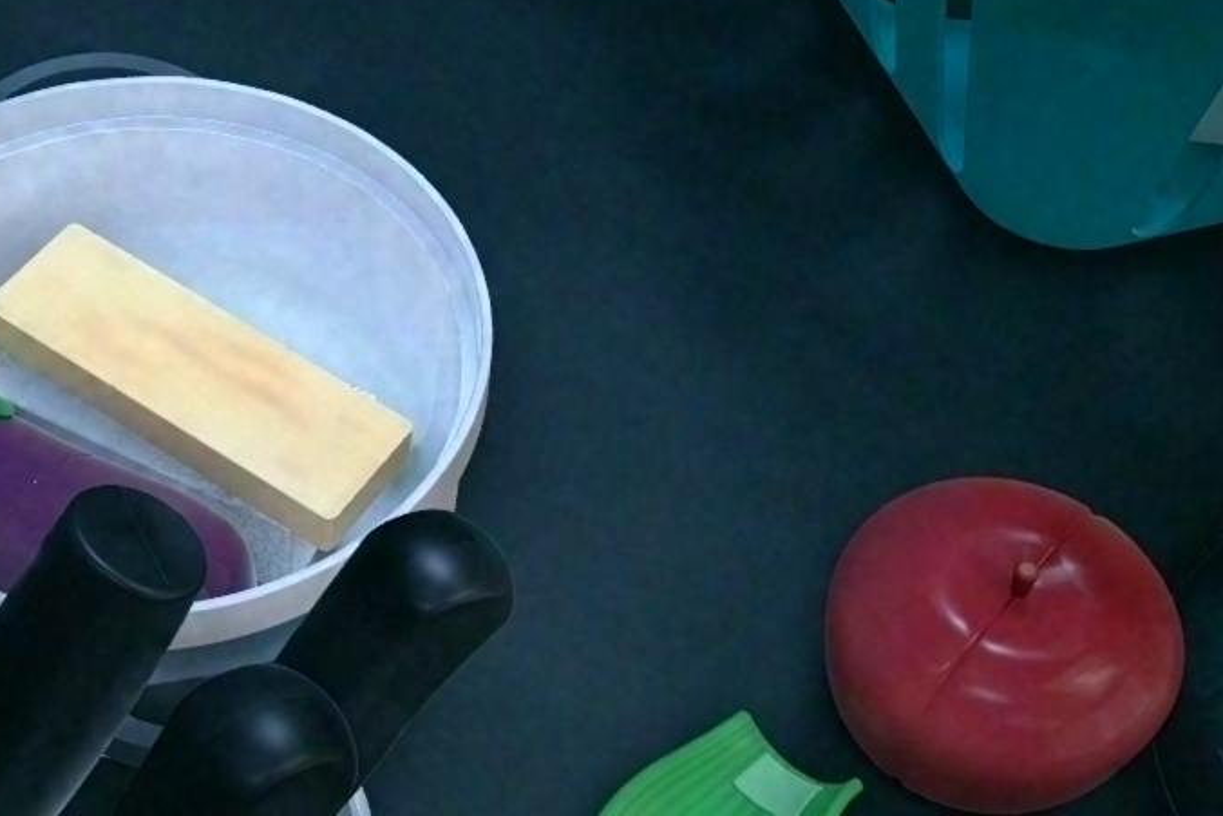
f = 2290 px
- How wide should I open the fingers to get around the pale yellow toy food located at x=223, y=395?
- 27 mm
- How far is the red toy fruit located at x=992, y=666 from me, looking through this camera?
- 350 mm
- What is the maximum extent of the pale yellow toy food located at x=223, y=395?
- 77 mm
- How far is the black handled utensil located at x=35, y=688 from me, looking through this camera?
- 205 mm
